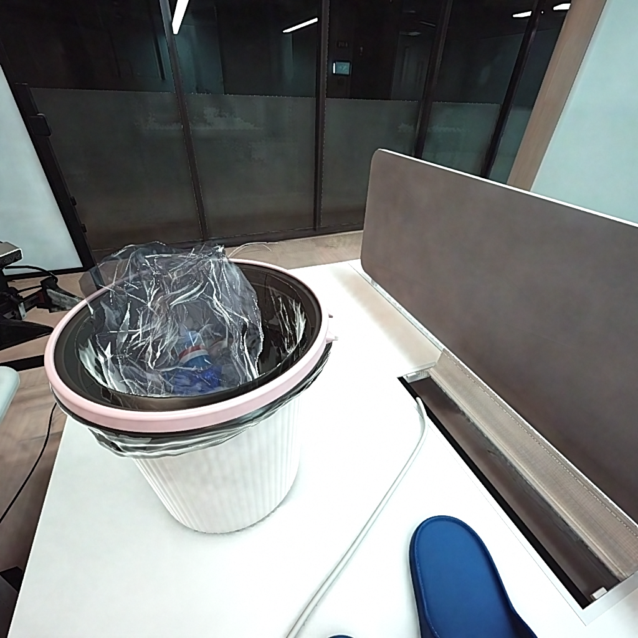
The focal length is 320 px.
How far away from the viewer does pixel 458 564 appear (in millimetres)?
359

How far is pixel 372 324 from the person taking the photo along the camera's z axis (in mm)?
756

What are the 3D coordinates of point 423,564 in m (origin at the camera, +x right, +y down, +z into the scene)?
(0.118, 0.275, 0.361)

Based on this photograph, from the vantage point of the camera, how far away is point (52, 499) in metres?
0.42

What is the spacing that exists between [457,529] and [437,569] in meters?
0.05

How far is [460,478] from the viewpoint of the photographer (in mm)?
459

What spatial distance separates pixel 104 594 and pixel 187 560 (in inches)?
3.30

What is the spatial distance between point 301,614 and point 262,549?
75 millimetres

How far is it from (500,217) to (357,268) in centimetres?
52.6

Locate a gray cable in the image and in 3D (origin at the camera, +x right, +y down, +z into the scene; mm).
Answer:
(321, 593), at (3, 293, 344)

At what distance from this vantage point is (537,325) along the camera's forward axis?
47.2cm

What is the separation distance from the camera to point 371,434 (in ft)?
1.68

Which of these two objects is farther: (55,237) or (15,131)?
(55,237)

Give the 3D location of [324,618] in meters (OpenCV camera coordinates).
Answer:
(0.006, 0.310, 0.333)

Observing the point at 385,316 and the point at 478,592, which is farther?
the point at 385,316

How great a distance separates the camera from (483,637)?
31.0cm

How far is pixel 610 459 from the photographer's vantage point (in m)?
0.41

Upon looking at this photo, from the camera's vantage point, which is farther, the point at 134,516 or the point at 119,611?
the point at 134,516
